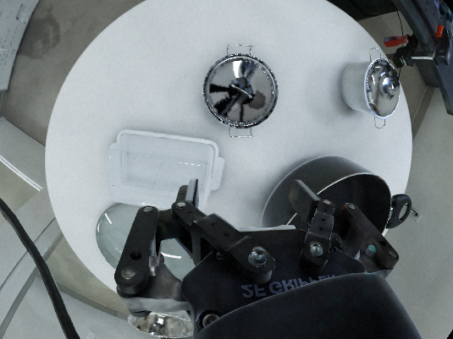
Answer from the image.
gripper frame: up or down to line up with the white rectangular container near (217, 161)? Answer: Down
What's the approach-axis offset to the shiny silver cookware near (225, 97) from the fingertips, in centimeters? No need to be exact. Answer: 11 centimeters
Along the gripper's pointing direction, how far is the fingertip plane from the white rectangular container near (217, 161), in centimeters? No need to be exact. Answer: 13 centimeters
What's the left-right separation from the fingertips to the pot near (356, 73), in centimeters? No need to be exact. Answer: Right 20 centimeters
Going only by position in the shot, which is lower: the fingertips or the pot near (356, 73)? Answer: The fingertips
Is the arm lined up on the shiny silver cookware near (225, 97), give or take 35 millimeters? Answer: No
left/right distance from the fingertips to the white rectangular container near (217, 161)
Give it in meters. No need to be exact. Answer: Left 0.02 meters
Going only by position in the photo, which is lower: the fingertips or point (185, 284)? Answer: Point (185, 284)
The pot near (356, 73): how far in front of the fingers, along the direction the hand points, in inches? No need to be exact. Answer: 4 inches
